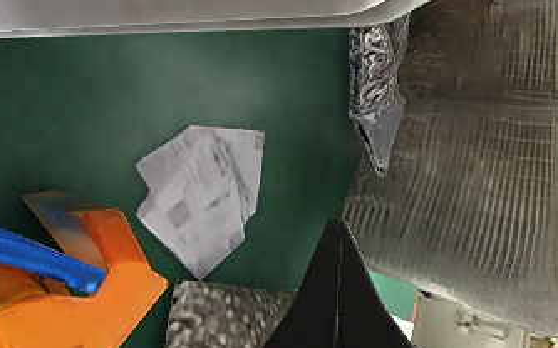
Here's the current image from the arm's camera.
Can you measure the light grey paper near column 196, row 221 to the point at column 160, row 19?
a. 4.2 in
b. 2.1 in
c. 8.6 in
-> c.
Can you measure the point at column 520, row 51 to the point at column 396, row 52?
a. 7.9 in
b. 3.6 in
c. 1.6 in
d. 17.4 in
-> a.
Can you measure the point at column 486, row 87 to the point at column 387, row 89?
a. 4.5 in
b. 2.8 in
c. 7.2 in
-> c.
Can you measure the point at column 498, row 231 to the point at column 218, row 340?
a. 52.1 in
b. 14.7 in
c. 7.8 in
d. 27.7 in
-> b.
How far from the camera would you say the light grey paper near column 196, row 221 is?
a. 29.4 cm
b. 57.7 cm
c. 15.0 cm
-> a.
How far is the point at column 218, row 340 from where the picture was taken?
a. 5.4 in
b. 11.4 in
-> b.
